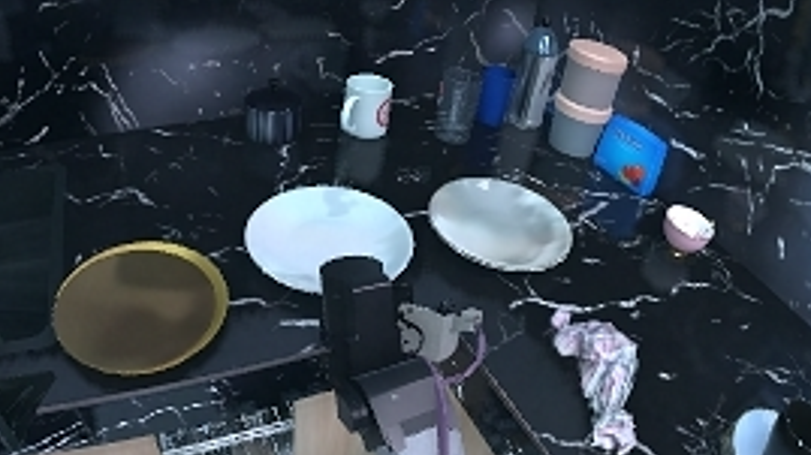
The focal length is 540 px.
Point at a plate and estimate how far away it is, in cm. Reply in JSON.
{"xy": [511, 218], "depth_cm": 86.1}
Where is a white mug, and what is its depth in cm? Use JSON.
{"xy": [366, 112], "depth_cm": 100.8}
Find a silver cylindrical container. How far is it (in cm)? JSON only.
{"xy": [532, 100], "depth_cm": 113.5}
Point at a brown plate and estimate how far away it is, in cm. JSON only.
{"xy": [152, 329], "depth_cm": 58.5}
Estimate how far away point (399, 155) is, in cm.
100.2
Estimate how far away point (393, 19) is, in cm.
109.1
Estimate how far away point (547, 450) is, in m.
0.517
